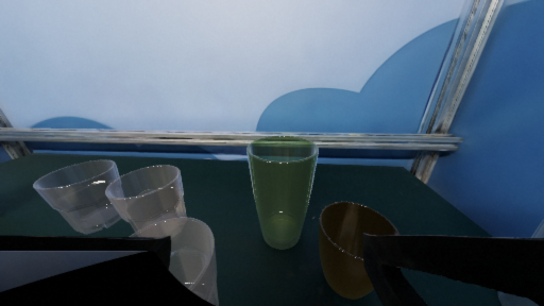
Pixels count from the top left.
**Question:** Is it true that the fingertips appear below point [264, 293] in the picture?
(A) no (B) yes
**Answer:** (A)

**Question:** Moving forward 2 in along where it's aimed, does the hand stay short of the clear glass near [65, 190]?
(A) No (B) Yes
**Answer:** (B)

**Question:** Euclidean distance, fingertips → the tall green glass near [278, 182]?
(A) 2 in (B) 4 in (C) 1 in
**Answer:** (B)

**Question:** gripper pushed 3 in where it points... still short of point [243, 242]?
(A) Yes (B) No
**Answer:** (A)

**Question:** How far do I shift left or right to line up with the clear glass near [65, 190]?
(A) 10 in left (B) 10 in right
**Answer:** (A)

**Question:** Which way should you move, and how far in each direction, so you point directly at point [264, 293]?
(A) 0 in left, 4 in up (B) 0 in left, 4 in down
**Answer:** (B)

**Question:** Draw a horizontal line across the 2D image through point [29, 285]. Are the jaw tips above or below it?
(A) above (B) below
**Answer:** (A)

